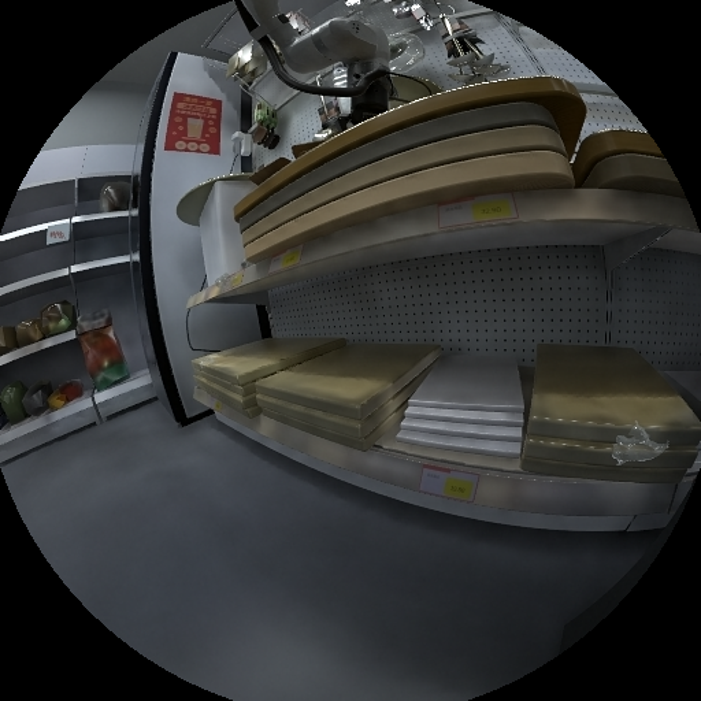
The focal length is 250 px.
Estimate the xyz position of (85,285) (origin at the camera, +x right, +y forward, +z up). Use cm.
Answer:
(-175.5, 98.5, 43.1)

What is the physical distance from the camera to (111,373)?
0.988 metres

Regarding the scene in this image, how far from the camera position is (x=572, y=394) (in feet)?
0.749

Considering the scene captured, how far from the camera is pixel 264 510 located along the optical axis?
1.394ft

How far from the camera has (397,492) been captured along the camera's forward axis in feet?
1.332

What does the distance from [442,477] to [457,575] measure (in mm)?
168

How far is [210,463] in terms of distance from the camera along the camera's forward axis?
592 mm

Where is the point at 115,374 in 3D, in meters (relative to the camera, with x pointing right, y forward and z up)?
(-1.331, 1.003, -0.136)

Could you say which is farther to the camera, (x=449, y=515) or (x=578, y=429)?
(x=449, y=515)

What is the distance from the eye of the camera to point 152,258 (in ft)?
2.295

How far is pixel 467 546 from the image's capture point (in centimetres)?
28.1

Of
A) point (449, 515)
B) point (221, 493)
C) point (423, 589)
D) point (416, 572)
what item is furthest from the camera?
point (221, 493)

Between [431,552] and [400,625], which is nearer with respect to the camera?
[400,625]

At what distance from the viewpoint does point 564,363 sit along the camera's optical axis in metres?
0.322

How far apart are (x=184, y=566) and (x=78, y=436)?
1.195m

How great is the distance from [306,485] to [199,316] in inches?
29.84

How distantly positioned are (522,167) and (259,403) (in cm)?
55.9
